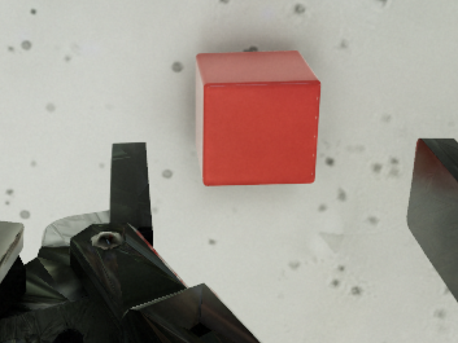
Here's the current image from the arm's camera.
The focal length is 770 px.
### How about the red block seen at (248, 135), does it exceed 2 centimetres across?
Yep.

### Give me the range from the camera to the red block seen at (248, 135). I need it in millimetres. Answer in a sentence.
In camera coordinates, the red block seen at (248, 135) has a depth of 202 millimetres.

